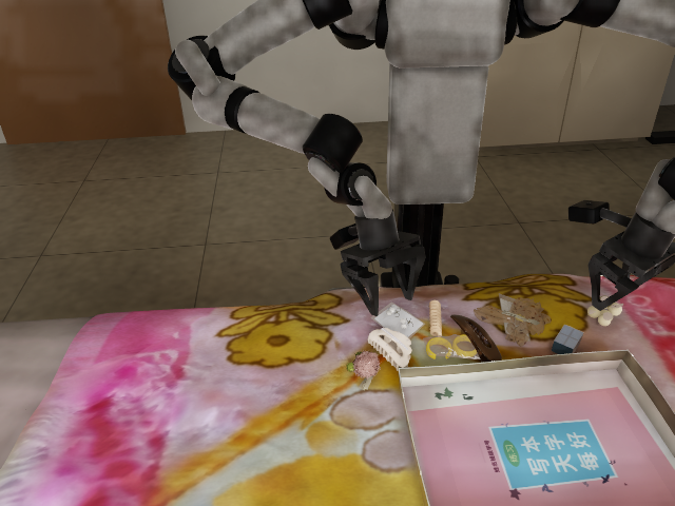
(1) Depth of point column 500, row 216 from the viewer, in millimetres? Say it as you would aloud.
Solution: Two thousand three hundred fifteen millimetres.
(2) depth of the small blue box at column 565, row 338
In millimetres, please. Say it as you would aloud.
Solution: Eight hundred twenty-six millimetres.
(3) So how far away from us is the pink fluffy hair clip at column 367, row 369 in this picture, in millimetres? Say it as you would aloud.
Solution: Eight hundred millimetres.
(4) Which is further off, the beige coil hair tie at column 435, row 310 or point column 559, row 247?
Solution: Point column 559, row 247.
